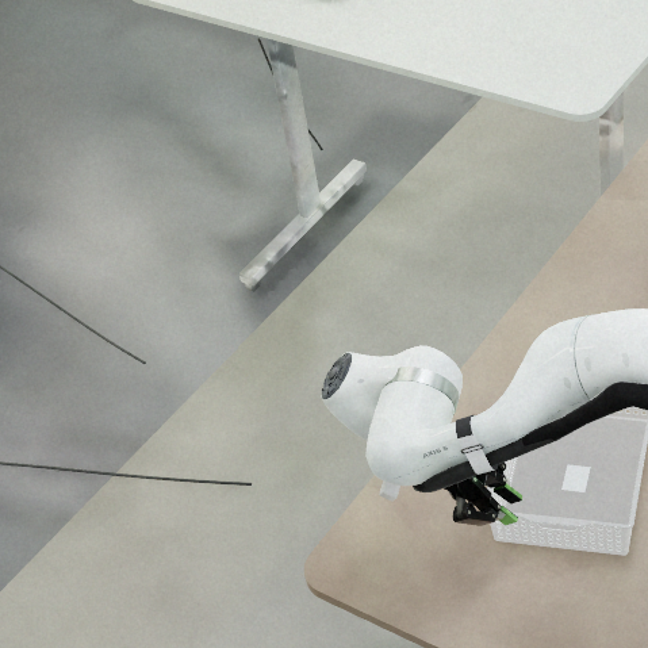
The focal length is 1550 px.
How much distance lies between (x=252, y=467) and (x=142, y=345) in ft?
1.796

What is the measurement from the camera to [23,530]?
11.715 feet

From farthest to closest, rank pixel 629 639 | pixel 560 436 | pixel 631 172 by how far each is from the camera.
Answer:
pixel 631 172 > pixel 629 639 > pixel 560 436

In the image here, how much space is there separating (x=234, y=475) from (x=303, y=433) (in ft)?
0.645

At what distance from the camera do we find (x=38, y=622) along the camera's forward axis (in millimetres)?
3368

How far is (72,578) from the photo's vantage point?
344.6cm

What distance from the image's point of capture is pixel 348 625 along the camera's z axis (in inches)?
127.72

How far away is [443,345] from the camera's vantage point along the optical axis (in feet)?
12.550

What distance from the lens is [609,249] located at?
263.9cm

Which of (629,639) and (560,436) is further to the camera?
(629,639)

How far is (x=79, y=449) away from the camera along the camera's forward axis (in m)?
3.738

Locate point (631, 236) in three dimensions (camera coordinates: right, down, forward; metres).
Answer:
(0.529, -0.152, 2.657)

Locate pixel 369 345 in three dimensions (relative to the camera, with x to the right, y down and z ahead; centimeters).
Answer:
(11.5, 5.4, 386.2)

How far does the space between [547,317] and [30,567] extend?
150.5cm

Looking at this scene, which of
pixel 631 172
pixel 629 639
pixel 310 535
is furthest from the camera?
pixel 310 535

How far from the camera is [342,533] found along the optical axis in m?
2.262

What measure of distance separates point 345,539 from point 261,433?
1449 mm

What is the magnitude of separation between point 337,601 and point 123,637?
1.245 metres

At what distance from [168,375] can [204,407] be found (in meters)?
0.162

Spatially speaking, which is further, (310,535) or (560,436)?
(310,535)

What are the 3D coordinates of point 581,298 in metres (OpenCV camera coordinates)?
(0.427, -0.043, 2.560)

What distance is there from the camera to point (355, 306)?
397.7 centimetres
